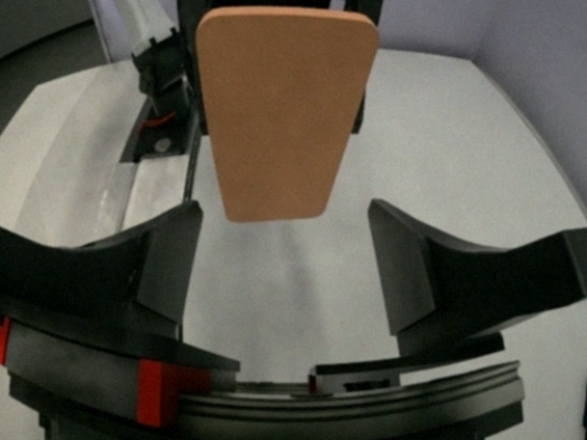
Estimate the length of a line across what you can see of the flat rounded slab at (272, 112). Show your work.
Physical size ≈ 7.6 cm
Endpoints: (205, 116), (358, 109)
Apparent size = √((358 − 205)² + (116 − 109)²) = 153 px
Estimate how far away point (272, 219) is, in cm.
22.5
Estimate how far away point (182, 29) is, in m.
0.153
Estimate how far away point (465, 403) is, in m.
0.028
